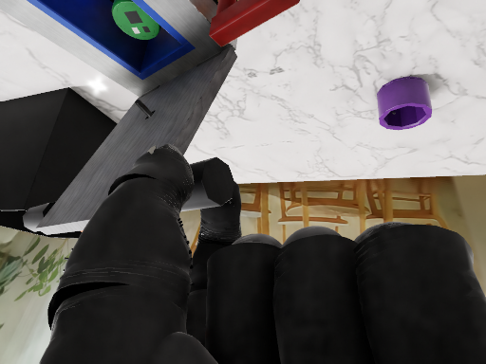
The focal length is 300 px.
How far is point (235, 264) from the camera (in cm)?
6.1
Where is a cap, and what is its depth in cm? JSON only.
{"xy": [403, 104], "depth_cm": 26.7}
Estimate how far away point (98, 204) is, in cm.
14.9
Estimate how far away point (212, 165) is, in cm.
10.9
